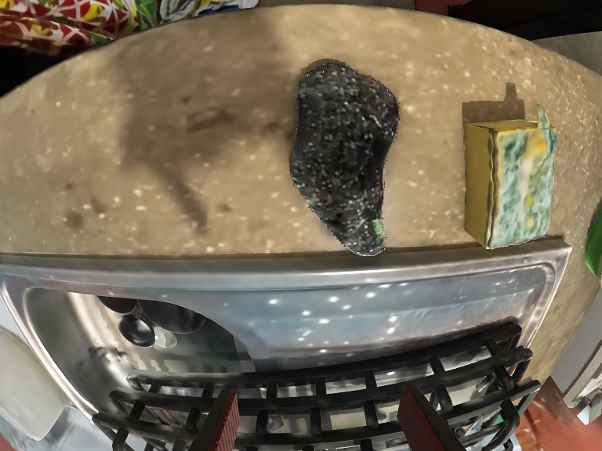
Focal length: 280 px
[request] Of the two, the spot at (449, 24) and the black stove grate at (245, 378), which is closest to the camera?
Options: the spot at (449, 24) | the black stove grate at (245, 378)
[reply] the spot at (449, 24)
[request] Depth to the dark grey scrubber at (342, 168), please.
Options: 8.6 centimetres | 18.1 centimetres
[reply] 18.1 centimetres
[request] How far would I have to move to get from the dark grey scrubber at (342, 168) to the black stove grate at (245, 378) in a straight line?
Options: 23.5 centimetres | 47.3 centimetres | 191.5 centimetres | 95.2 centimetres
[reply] 23.5 centimetres
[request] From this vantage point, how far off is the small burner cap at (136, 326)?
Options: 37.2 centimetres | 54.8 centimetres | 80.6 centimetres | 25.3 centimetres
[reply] 37.2 centimetres
